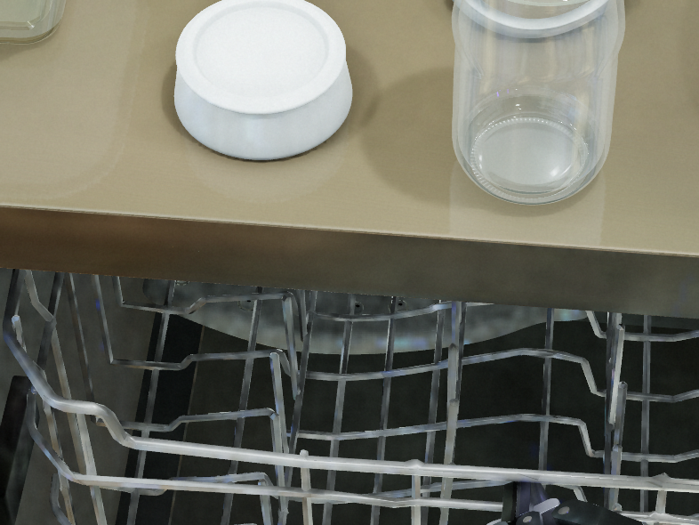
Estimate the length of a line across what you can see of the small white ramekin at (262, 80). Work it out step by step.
True span ~ 7.0 cm
Edge pixels: (176, 80), (350, 80)
Apparent span = 350 - 176 = 174 px
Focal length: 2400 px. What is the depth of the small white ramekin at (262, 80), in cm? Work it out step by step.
Distance = focal length * true span / apparent span = 2400 * 7.0 / 174 = 96.6 cm
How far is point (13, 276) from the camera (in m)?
1.120
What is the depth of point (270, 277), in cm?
97.3
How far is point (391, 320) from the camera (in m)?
1.333
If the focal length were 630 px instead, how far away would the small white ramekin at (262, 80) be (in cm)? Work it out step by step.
Distance = focal length * true span / apparent span = 630 * 7.0 / 174 = 25.3 cm
